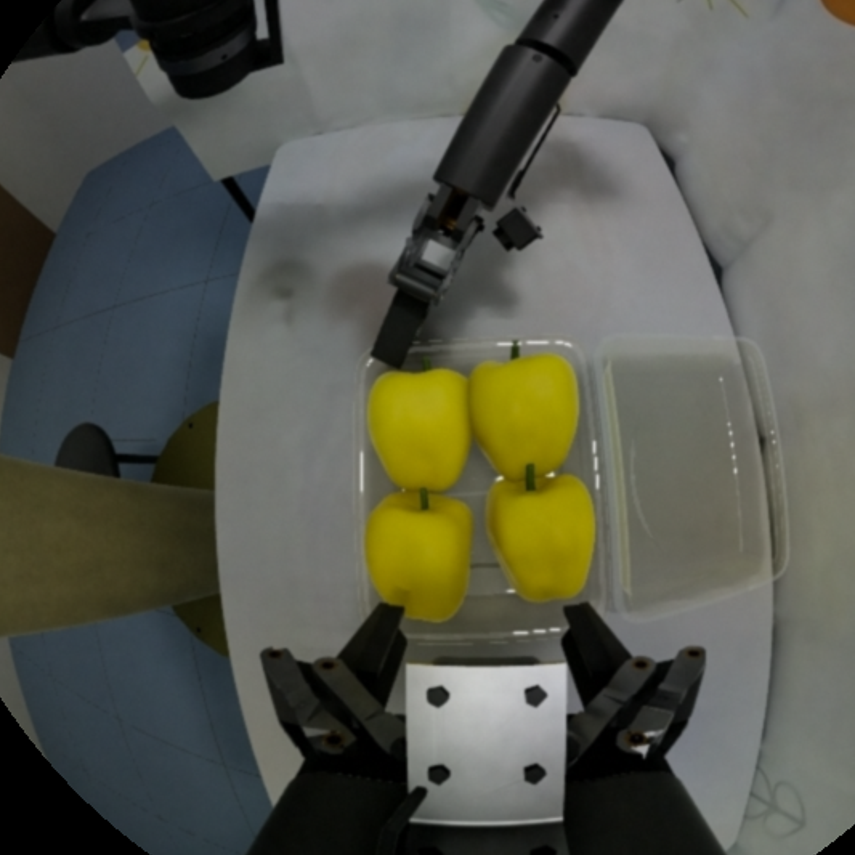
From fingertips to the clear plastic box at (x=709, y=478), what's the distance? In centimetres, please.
Distance is 23.1 centimeters.

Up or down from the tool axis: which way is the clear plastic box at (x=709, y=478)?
You'd move up.

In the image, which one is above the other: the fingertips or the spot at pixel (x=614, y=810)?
The fingertips appear above the spot at pixel (x=614, y=810) in the image.

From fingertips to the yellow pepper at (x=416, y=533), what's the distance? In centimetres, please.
Distance is 6.5 centimeters.

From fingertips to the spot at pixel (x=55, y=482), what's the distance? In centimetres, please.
Distance is 36.7 centimeters.

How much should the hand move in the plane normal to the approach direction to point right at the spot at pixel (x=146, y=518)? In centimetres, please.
The gripper should go 34.1 centimeters left and 1.4 centimeters down.

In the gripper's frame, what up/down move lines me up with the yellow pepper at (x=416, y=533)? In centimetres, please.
You'd move 3.1 centimeters up.

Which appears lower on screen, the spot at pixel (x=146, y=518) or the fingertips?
In the picture, the fingertips appear lower than the spot at pixel (x=146, y=518).

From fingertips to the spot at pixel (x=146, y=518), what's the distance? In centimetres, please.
Distance is 36.1 centimeters.

